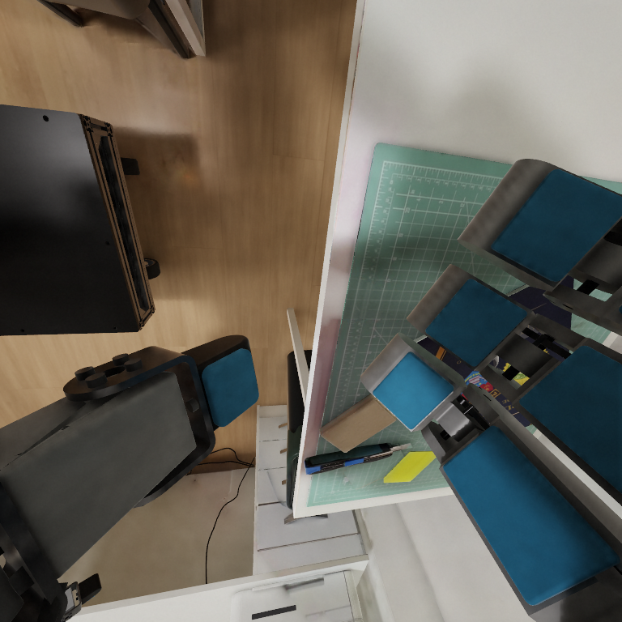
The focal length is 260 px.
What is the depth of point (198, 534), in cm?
139.6
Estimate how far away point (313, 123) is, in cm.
89.0
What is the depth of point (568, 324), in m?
0.37
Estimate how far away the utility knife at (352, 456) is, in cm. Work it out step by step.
Real span ≈ 19.2 cm
Edge pixels: (304, 466), (411, 445)
Apparent span = sqrt((411 - 304)^2 + (466 - 445)^2) = 109 px
Depth = focal length * real span / apparent span = 260 * 19.2 / 109 = 45.8 cm
